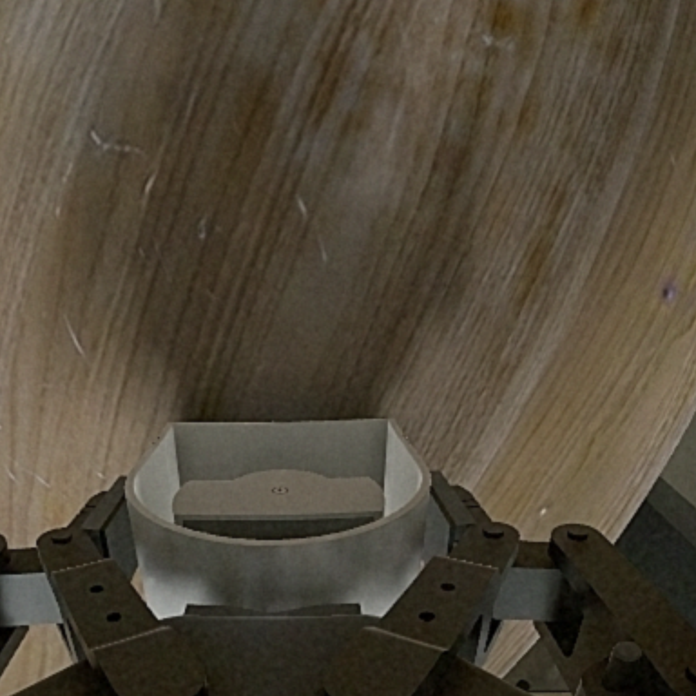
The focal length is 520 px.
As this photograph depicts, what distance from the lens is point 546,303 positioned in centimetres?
20.1

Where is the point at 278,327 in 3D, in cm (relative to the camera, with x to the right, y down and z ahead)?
(-2.5, -0.7, 18.7)

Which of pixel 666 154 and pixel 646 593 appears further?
pixel 666 154

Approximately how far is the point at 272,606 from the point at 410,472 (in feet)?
0.198

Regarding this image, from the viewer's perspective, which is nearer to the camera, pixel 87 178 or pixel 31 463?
pixel 87 178

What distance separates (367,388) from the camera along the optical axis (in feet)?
0.656

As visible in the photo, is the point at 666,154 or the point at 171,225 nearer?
the point at 171,225

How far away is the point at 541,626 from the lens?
4.03 inches

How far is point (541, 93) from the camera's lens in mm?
175

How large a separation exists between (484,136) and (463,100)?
0.015 meters

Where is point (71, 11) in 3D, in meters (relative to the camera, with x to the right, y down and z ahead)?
(-0.094, -0.119, 0.139)

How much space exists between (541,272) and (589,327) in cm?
3.6

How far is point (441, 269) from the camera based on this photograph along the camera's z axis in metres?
0.190

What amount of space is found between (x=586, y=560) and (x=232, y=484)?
0.094m

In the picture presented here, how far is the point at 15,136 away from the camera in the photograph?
150mm

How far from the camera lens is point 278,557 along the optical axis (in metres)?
0.095

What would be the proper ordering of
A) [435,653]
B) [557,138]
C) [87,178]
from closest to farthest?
[435,653]
[87,178]
[557,138]

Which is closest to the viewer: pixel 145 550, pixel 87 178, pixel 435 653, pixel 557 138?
pixel 435 653

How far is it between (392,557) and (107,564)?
59 millimetres

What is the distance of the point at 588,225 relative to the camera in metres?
0.194

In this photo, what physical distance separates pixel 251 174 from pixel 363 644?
0.489 ft

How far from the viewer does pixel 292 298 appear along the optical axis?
0.606ft

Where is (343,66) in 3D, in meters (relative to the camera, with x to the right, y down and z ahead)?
(0.001, -0.096, 0.162)
